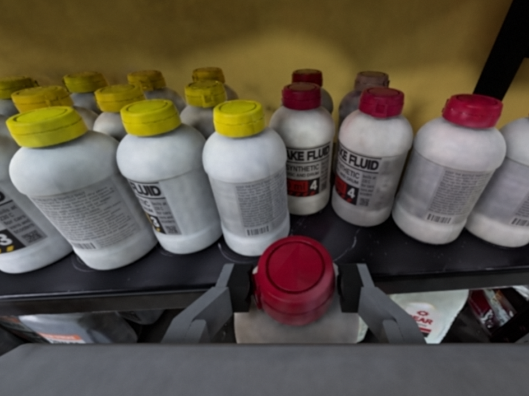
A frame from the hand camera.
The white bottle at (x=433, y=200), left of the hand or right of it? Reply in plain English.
In this image, the white bottle at (x=433, y=200) sits on the gripper's right.
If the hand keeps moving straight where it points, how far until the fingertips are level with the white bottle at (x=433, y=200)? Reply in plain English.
The along-axis distance from the fingertips to the white bottle at (x=433, y=200) works out to 106 mm.
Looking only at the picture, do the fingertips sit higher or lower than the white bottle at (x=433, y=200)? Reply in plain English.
In the picture, the fingertips appear lower than the white bottle at (x=433, y=200).
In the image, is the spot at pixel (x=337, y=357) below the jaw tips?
Yes.
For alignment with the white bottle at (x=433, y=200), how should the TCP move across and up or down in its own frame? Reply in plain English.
The alignment correction needed for the white bottle at (x=433, y=200) in the tool frame is 139 mm to the right and 13 mm down.
